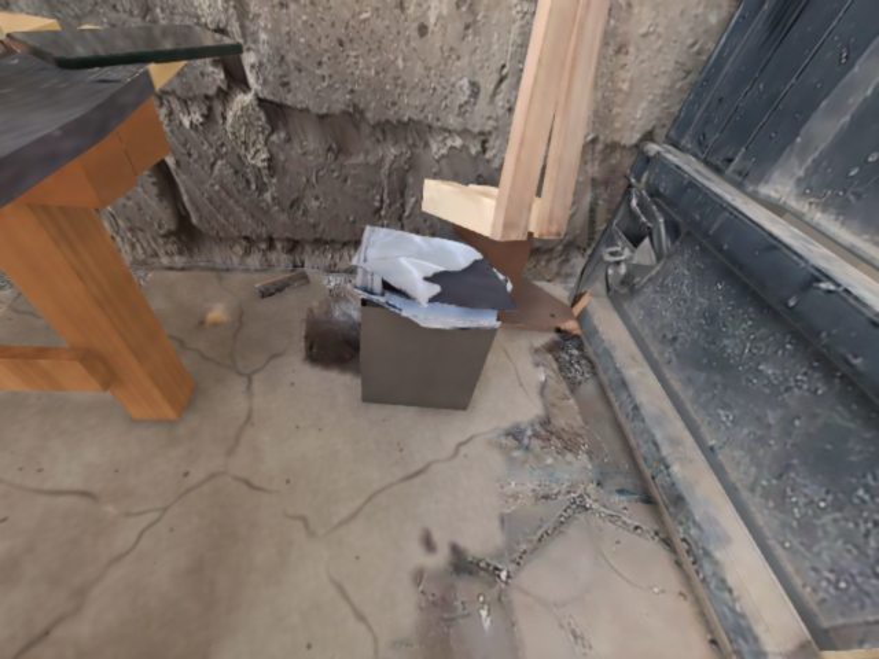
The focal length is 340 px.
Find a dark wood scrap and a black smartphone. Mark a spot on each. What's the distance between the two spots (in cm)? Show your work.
Dark wood scrap: at (289, 282), depth ~ 70.0 cm
Black smartphone: at (190, 37), depth ~ 34.8 cm
Difference in the image plane ~ 20.7 cm
Depth difference = 70.0 - 34.8 = 35.2 cm
Total distance = sqrt(difference in the image plane**2 + depth difference**2) = sqrt(20.7**2 + 35.2**2) = 40.8 cm
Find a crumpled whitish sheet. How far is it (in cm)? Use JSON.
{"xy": [378, 250], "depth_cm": 47.5}
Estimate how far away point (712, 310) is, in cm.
46.2
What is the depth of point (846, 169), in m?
0.336
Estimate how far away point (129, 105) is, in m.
0.272
